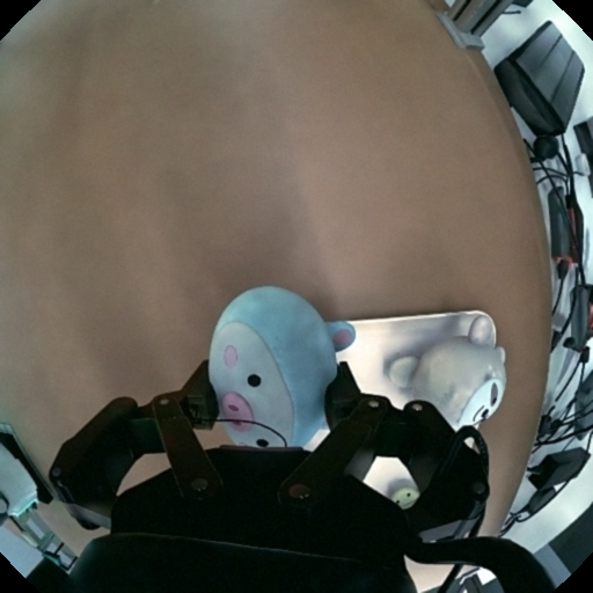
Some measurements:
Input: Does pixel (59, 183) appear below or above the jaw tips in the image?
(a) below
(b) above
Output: b
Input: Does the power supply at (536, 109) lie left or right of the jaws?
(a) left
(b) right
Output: b
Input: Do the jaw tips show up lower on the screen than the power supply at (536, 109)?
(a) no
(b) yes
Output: b
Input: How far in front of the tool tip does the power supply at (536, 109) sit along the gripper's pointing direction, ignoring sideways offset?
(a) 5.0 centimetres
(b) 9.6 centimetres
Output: a
